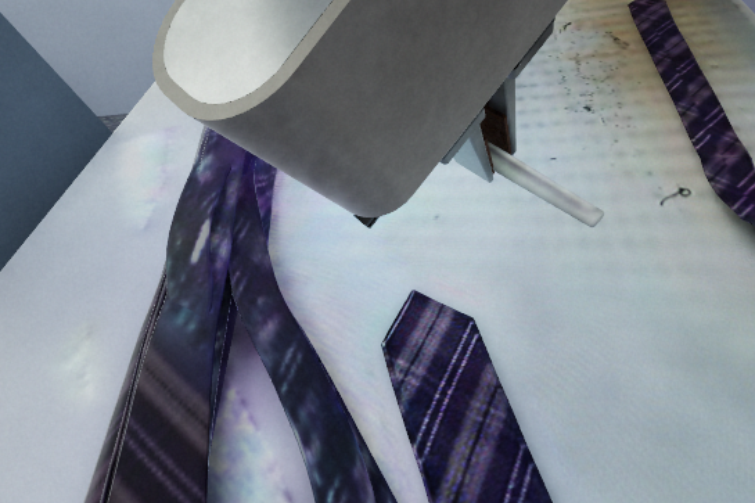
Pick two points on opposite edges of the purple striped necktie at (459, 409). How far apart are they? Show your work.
Real size ≈ 7.1 cm
Edges: (407, 432), (504, 390)
Size in pixels = √((504 − 407)² + (432 − 390)²) = 106 px
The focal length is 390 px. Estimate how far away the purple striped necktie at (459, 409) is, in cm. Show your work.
Depth = focal length × real size ÷ size in pixels = 390 × 7.1 ÷ 106 = 26.1 cm
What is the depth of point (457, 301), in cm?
31.5
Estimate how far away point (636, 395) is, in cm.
24.9
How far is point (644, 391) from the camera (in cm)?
24.9
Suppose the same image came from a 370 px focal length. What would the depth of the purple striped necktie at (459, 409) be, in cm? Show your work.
Depth = focal length × real size ÷ size in pixels = 370 × 7.1 ÷ 106 = 24.8 cm
